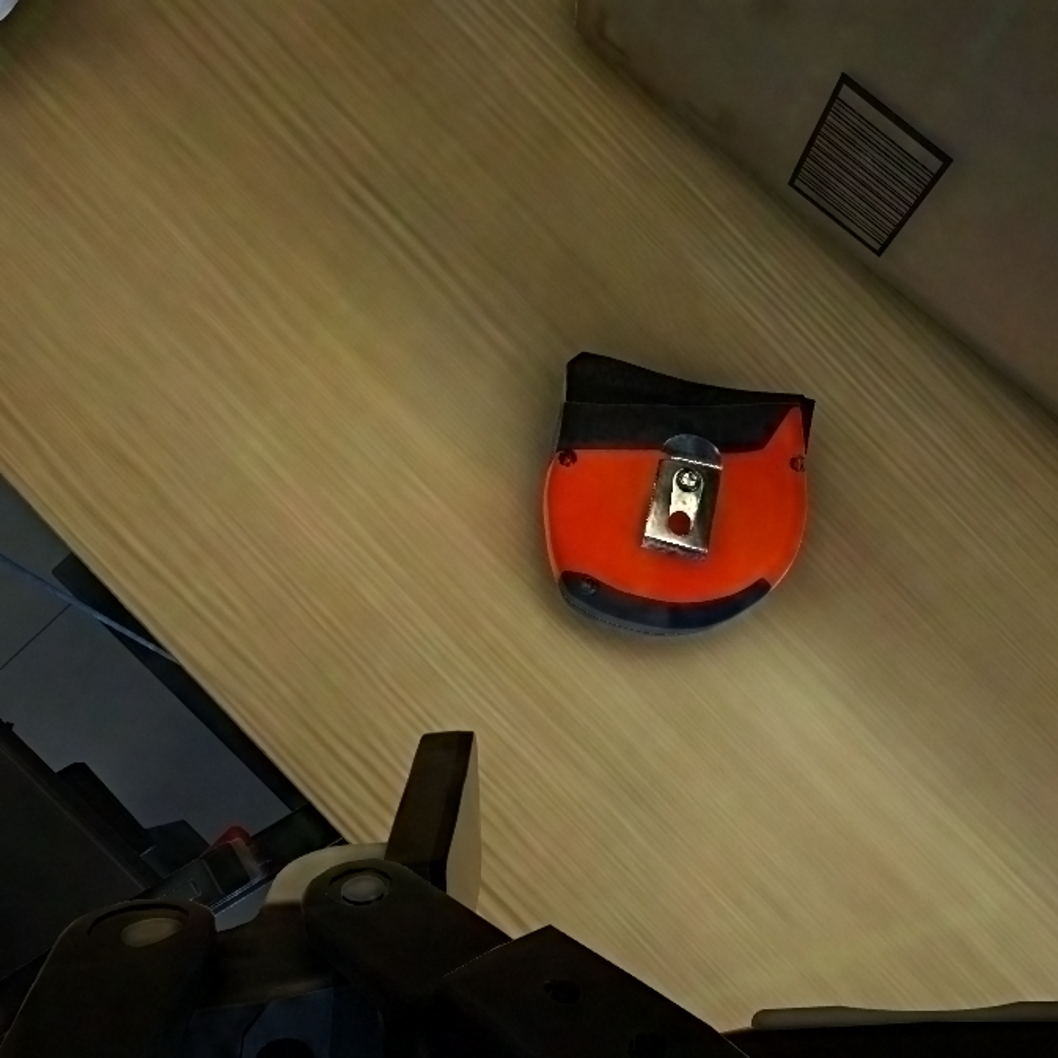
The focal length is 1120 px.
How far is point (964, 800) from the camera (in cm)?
37.0
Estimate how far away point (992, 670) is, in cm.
37.6
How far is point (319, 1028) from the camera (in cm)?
10.2
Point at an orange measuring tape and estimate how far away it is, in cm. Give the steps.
Position in the image: (711, 522)
Edge pixels: (545, 480), (803, 529)
Span in the image = √((803 - 545)² + (529 - 480)²) = 263 px
Real span ≈ 7.8 cm
Depth = focal length × real span / span in the image = 1120 × 7.8 / 263 = 33.2 cm
